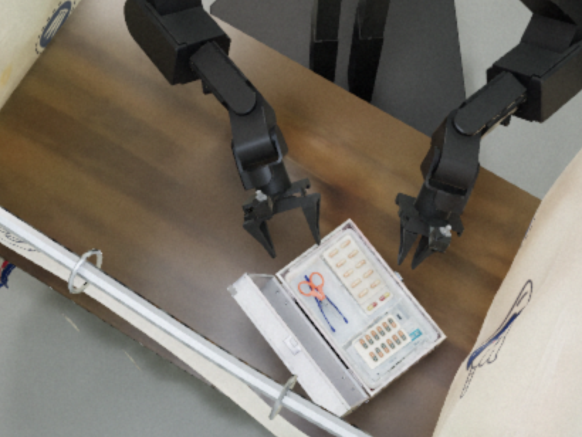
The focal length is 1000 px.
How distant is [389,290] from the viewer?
1697 millimetres

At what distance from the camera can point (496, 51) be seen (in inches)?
106.80

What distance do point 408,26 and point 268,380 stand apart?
72.61 inches

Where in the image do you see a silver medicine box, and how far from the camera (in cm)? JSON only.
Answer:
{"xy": [301, 334], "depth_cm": 163.8}

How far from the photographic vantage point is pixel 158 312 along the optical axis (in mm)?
764

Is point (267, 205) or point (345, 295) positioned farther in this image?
point (345, 295)

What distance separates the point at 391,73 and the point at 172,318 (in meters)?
1.758

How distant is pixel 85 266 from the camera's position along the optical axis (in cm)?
77.4

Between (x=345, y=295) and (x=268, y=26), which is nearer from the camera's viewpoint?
(x=345, y=295)

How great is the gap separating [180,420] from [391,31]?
1080 mm

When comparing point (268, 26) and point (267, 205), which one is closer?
point (267, 205)

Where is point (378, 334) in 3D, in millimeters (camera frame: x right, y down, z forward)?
(145, 193, 1669)

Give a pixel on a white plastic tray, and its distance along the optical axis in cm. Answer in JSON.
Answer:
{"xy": [337, 291], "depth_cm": 169.7}

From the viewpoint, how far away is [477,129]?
4.872 feet

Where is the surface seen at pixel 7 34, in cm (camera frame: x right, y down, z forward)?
(-47.2, -30.6, 168.2)

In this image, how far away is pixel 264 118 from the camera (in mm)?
1528

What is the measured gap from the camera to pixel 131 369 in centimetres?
247.7

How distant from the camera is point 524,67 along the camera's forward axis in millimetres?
1553

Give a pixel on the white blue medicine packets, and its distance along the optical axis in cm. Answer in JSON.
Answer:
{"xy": [409, 328], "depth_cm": 166.9}

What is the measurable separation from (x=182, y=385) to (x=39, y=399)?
351 millimetres
